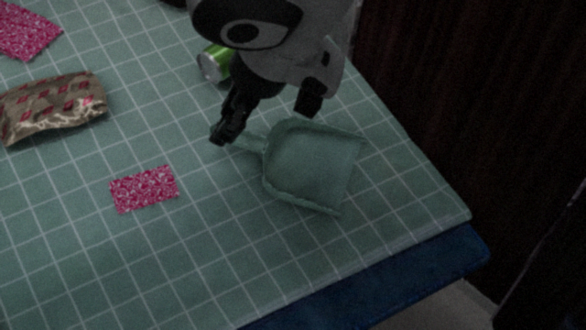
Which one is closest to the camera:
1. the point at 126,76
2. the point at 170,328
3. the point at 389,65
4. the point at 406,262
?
the point at 170,328

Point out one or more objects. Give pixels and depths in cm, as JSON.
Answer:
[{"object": "card", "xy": [146, 192], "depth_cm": 100.4}, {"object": "light green dustpan", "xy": [328, 159], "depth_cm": 105.3}, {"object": "shiny patterned pouch", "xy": [62, 99], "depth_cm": 105.4}]

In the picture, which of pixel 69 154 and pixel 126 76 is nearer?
pixel 69 154

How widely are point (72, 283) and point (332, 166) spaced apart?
1.254 ft

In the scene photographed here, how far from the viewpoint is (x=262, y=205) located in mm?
1004

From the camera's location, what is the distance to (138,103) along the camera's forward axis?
1.099 m

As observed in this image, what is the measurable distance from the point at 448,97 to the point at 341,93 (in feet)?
0.905

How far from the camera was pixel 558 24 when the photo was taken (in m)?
1.054

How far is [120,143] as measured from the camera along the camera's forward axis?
1.054m

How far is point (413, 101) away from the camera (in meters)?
1.396

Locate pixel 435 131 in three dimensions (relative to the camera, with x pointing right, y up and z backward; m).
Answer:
(0.270, 0.063, -1.401)

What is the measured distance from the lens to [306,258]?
0.960 m

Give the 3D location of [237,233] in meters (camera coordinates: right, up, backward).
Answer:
(-0.073, -0.090, -0.977)

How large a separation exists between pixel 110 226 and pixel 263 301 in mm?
227

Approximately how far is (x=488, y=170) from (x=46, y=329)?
0.823 m

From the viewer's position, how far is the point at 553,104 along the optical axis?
1.150 meters

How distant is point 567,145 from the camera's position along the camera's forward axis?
3.859ft
